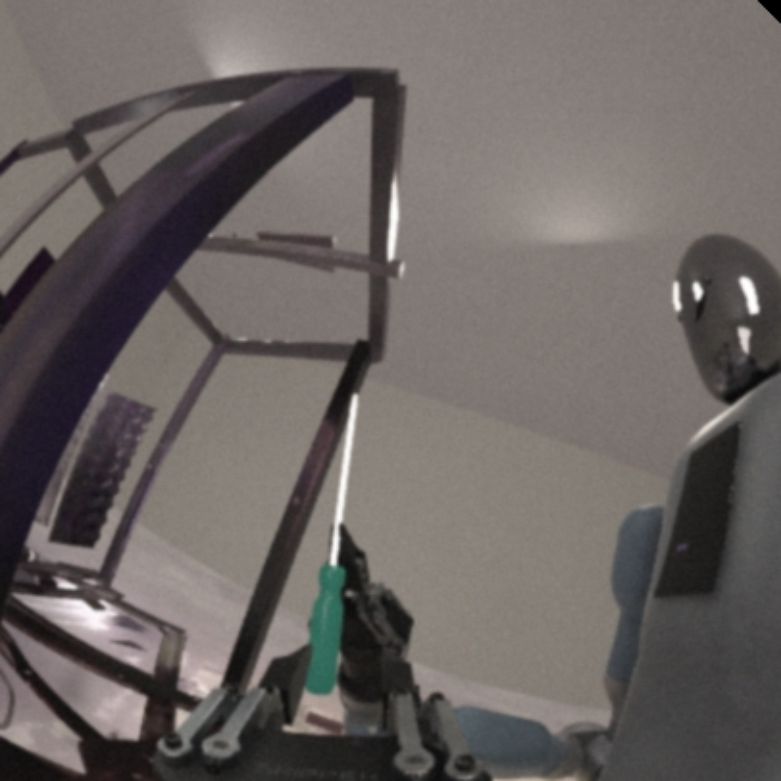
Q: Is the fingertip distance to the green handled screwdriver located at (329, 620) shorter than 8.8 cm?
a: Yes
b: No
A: a
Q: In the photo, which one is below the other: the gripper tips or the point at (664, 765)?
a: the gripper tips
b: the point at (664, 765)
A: b
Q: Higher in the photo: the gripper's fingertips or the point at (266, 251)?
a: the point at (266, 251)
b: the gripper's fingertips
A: a
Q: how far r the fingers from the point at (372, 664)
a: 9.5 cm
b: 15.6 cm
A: b
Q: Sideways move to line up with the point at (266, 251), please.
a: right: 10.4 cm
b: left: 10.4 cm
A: b
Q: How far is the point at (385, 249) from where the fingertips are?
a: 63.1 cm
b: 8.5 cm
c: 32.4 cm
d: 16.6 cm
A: c
